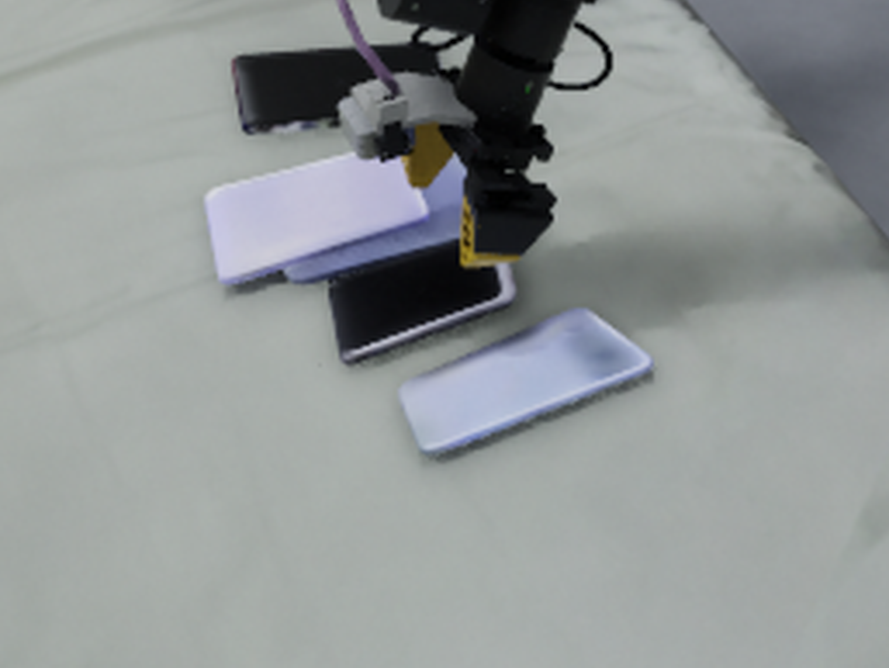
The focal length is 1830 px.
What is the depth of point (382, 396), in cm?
124.0
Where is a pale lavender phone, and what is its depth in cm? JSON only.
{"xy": [351, 188], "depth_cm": 135.9}
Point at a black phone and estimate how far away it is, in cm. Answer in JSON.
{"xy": [375, 323], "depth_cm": 127.3}
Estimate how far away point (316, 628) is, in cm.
110.6
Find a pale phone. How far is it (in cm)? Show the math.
Location: (458, 392)
Opposite edges: (408, 419), (623, 335)
Apparent size = sqrt((623 - 408)^2 + (419 - 335)^2) = 231 px
Real size ≈ 16.5 cm
Distance from the camera = focal length * real size / apparent size = 1830 * 16.5 / 231 = 130.7 cm
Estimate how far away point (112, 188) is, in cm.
137.6
